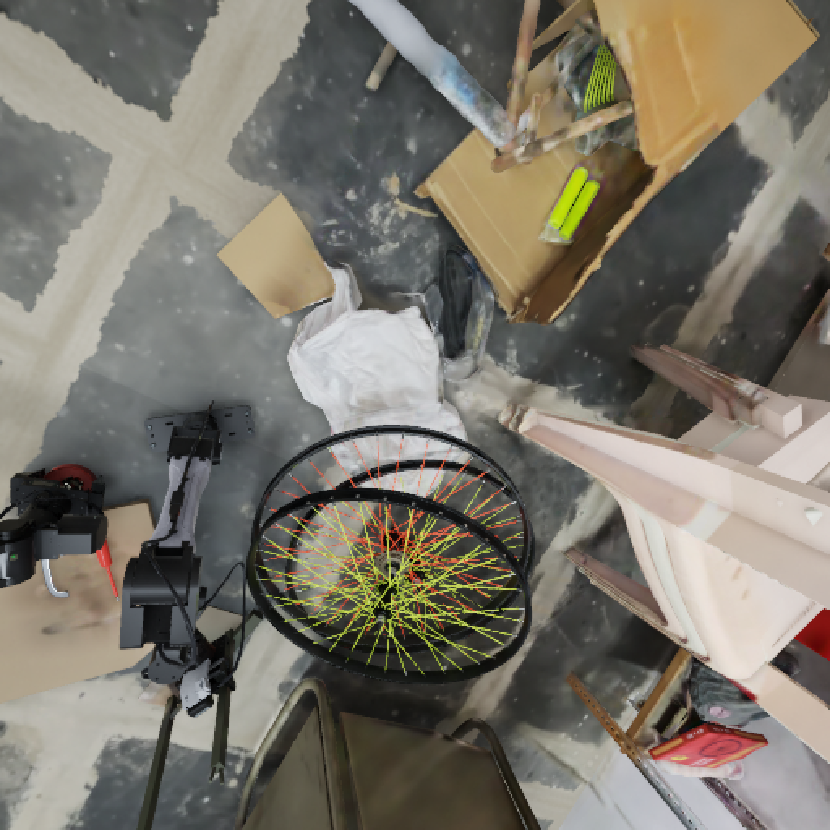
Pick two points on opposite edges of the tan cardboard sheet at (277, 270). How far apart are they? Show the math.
Actual size ~ 16.1 cm
Edges: (253, 293), (312, 240)
Size in the image = sqrt((312 - 253)**2 + (293 - 240)**2) = 79 px
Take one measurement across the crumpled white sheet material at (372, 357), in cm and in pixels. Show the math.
Actual size ~ 30.2 cm
Edges: (297, 382), (434, 338)
Size in the image = sqrt((434 - 297)**2 + (382 - 338)**2) = 144 px
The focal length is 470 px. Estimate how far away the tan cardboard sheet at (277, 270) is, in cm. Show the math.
Depth = focal length * actual size / size in the image = 470 * 16.1 / 79 = 95.8 cm
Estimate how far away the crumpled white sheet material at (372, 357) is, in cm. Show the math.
Depth = focal length * actual size / size in the image = 470 * 30.2 / 144 = 98.6 cm
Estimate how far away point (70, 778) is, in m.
1.066
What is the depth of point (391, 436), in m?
0.960
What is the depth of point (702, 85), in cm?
84.0
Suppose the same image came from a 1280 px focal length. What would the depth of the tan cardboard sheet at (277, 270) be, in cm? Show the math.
Depth = focal length * actual size / size in the image = 1280 * 16.1 / 79 = 260.9 cm
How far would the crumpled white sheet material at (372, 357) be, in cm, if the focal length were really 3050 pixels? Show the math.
Depth = focal length * actual size / size in the image = 3050 * 30.2 / 144 = 639.7 cm
